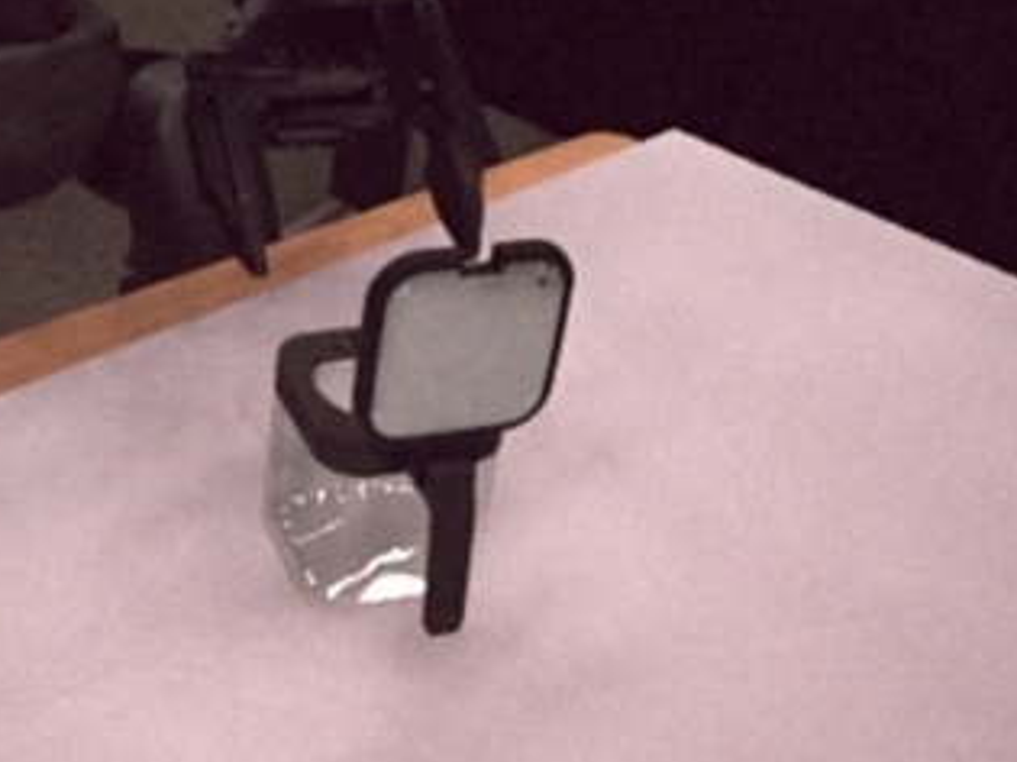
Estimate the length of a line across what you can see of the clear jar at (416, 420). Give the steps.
Real size ≈ 8.6 cm
Edge pixels: (274, 390), (500, 439)
Size in the image = √((500 - 274)² + (439 - 390)²) = 231 px
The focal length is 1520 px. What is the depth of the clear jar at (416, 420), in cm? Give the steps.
Depth = focal length × real size / size in the image = 1520 × 8.6 / 231 = 56.6 cm
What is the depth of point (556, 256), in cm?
49.1
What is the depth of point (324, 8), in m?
0.597
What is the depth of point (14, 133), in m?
0.837
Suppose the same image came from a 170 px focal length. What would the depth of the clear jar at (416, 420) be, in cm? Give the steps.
Depth = focal length × real size / size in the image = 170 × 8.6 / 231 = 6.3 cm
